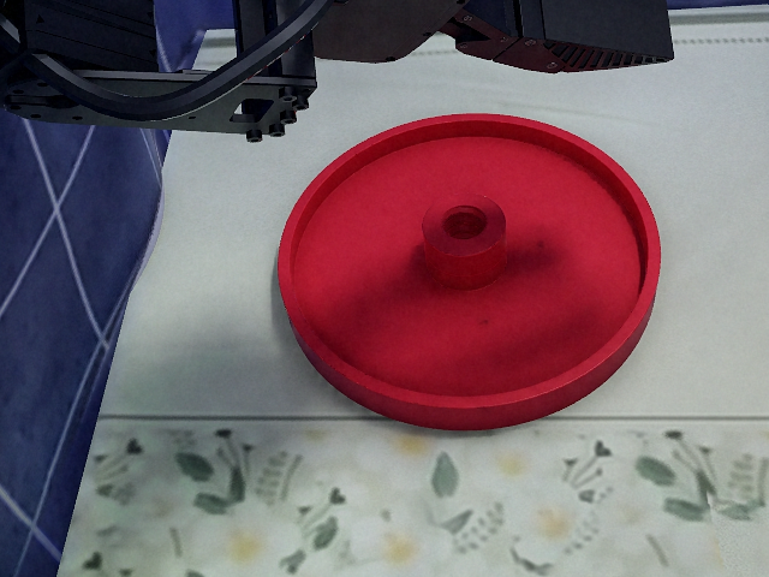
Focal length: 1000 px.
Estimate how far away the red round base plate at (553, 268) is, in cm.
50.5
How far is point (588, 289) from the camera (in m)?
0.509
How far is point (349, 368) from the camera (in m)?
0.479
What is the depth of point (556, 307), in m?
0.504
